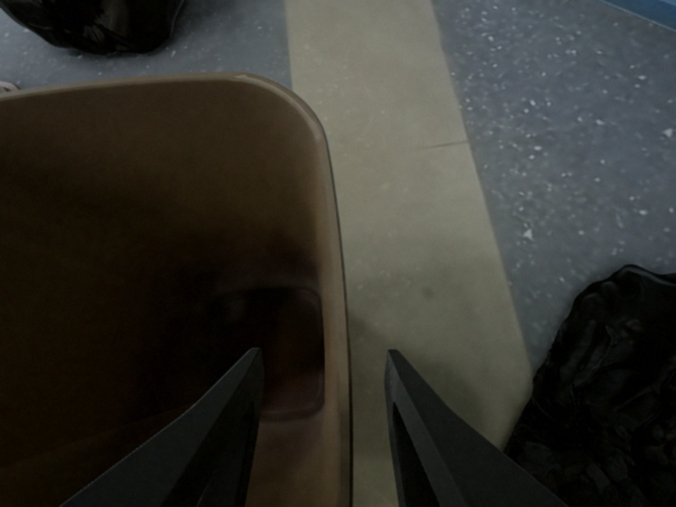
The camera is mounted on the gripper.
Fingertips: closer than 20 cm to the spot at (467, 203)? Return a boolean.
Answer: false
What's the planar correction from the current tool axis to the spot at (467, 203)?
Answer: right 15.5 cm and down 5.5 cm
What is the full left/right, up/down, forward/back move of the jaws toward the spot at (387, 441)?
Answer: right 5.3 cm, down 23.3 cm and forward 12.5 cm
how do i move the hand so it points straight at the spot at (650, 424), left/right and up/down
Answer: right 27.2 cm and down 18.7 cm
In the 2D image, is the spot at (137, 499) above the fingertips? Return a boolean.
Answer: false
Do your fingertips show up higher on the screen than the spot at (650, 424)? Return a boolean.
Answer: true
